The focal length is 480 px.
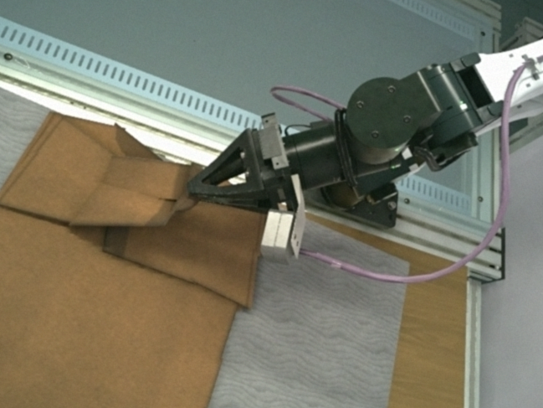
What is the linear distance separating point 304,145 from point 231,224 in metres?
0.151

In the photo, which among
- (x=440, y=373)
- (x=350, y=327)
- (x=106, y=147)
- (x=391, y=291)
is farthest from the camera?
(x=440, y=373)

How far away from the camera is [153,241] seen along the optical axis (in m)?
0.513

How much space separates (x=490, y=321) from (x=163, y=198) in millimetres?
599

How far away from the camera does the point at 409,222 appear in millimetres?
772

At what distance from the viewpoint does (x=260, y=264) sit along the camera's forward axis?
0.560 meters

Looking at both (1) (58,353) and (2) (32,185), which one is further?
(2) (32,185)

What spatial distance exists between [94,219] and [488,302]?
0.659 metres

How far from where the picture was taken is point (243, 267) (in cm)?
54.2

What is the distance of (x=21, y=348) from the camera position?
1.439 ft

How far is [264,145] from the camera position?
43.0 cm

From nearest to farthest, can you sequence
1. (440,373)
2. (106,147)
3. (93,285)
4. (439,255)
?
(93,285) → (106,147) → (440,373) → (439,255)

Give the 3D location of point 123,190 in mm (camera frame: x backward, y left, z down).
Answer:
(-496, 154, -14)

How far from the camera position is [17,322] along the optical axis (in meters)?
0.445

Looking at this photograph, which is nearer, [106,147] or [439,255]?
[106,147]

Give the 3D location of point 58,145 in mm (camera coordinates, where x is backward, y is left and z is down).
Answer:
(-508, 227, -62)

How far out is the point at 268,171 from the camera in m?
0.432

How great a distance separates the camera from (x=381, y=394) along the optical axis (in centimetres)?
56.4

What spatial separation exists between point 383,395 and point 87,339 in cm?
34.1

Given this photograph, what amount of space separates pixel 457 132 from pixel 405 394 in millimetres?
400

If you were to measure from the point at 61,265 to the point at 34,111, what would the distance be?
175 mm

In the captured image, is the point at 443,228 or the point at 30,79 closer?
the point at 30,79

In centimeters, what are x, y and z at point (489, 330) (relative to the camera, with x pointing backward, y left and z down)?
(-79.5, -35.8, 20.8)
